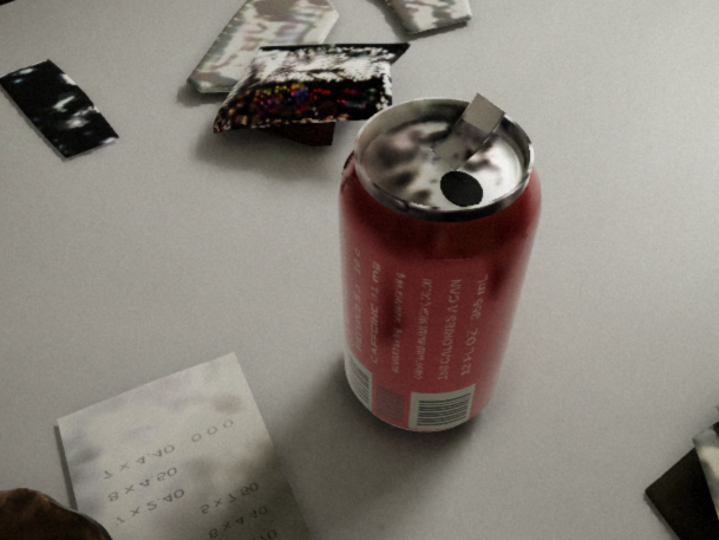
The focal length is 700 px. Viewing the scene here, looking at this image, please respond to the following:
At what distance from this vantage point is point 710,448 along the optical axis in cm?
26.5

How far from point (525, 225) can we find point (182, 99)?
0.985ft

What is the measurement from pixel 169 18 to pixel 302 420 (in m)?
0.351

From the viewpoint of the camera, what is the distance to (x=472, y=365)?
0.249 metres

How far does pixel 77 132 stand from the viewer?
41.9 cm

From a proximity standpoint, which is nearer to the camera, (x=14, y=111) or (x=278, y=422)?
(x=278, y=422)

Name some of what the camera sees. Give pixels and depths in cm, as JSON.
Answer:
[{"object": "red soda can", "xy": [412, 229], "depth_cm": 20.2}, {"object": "black strip", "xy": [82, 123], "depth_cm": 42.5}]

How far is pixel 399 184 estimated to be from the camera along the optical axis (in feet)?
0.692

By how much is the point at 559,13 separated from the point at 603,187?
0.620ft

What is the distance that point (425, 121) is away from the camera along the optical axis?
23.2 centimetres

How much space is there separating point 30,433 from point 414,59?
32.8cm

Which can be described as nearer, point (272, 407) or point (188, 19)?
point (272, 407)

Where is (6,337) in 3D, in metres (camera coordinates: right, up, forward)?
(-0.162, -0.031, 0.321)

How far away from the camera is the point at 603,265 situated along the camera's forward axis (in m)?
0.347

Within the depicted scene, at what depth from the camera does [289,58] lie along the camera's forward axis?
443 millimetres

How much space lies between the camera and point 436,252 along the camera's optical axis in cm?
20.3

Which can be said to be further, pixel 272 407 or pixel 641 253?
pixel 641 253

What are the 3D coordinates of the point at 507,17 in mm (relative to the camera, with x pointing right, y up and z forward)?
(106, 182, 508)
